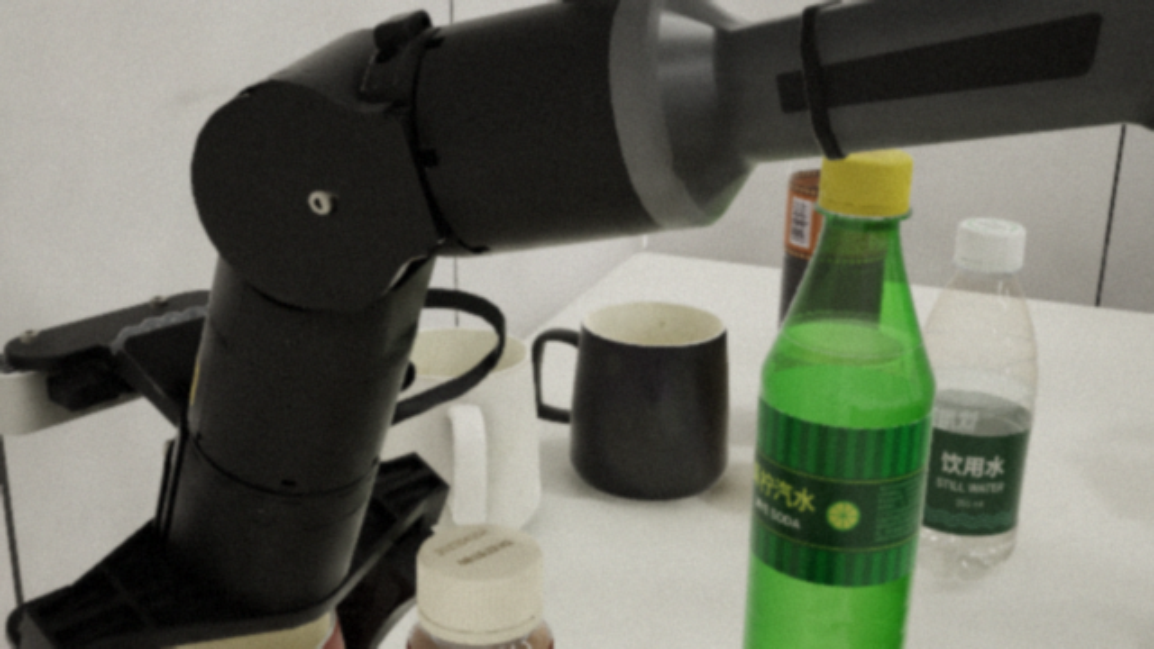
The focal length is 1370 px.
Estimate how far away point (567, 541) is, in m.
0.715
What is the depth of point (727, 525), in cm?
73.7
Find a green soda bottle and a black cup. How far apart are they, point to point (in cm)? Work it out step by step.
Green soda bottle: at (859, 494), depth: about 46.5 cm
Black cup: at (657, 350), depth: about 73.6 cm
Difference in the image plane: about 6.8 cm
Depth difference = 73.6 - 46.5 = 27.1 cm
Distance = sqrt(difference in the image plane^2 + depth difference^2) = sqrt(6.8^2 + 27.1^2) = 27.9 cm
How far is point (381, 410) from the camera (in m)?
0.379
